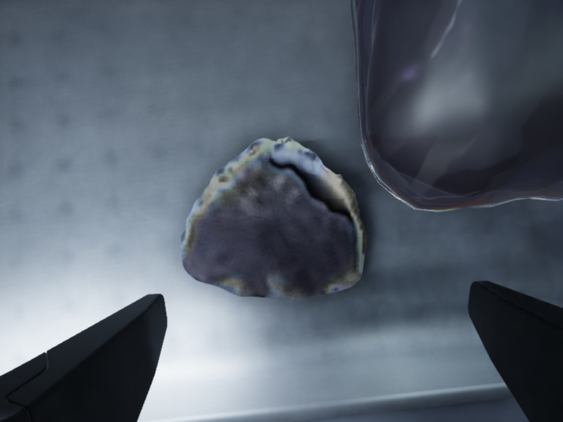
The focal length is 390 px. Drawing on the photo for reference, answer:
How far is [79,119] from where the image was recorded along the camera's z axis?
0.20 m

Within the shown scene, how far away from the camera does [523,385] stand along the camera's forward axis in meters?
0.09

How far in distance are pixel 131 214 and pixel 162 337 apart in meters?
0.10

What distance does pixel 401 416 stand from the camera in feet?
0.55

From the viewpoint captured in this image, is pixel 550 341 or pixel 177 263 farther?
pixel 177 263

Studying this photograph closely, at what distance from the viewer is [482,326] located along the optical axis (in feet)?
0.34

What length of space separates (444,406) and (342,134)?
0.435 feet

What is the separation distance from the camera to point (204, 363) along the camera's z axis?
0.18m

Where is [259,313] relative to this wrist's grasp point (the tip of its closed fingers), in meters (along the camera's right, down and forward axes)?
(-0.020, 0.021, 0.070)

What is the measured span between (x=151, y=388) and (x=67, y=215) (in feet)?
0.30

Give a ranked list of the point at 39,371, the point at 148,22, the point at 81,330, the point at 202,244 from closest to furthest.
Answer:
1. the point at 39,371
2. the point at 202,244
3. the point at 81,330
4. the point at 148,22

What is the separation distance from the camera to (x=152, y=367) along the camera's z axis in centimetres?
9.7

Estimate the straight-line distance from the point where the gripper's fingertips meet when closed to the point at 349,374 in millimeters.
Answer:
83

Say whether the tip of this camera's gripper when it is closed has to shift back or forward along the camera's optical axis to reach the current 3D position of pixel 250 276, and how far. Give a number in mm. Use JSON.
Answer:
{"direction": "forward", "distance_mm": 48}

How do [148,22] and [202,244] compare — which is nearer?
[202,244]

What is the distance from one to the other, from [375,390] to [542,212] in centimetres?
11.5

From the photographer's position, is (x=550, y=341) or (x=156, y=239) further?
(x=156, y=239)

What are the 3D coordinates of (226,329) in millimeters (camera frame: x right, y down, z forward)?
(-26, 55, 179)

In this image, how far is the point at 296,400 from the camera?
17.5cm

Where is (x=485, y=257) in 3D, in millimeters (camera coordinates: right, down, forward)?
(96, 22, 182)

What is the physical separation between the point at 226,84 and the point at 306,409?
159mm

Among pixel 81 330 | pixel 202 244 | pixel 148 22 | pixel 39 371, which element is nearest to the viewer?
pixel 39 371

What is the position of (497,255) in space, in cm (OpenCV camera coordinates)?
(10.1, 2.1, 18.3)

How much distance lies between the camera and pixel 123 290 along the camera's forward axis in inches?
7.19

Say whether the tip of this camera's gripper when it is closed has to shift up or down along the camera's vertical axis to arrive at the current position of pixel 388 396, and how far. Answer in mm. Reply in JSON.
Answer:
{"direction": "down", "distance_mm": 57}

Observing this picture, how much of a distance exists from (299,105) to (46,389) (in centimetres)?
16.2

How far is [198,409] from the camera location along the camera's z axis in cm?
17.5
